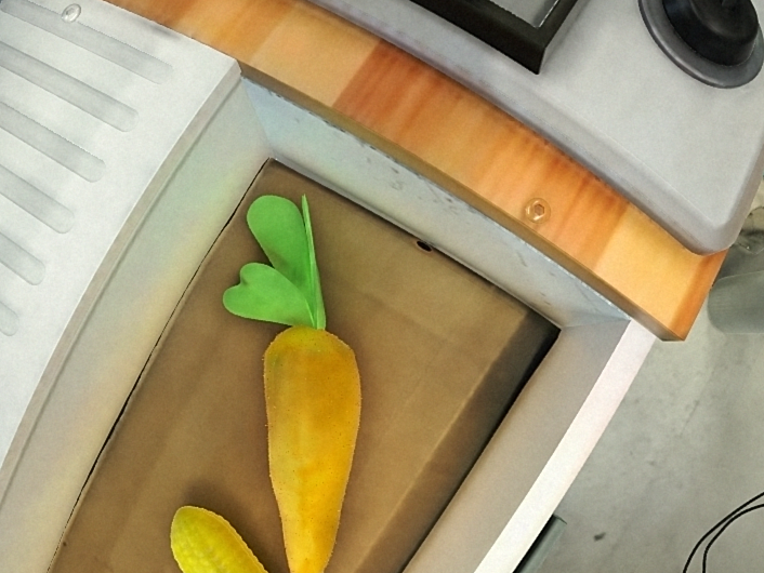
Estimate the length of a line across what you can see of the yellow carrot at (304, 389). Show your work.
Actual span ≈ 14.2 cm
Edge pixels: (257, 199), (338, 527)
Span in the image = √((338 − 257)² + (527 − 199)²) = 338 px
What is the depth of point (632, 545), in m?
0.737
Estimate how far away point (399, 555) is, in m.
0.247
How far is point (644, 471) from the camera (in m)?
0.732
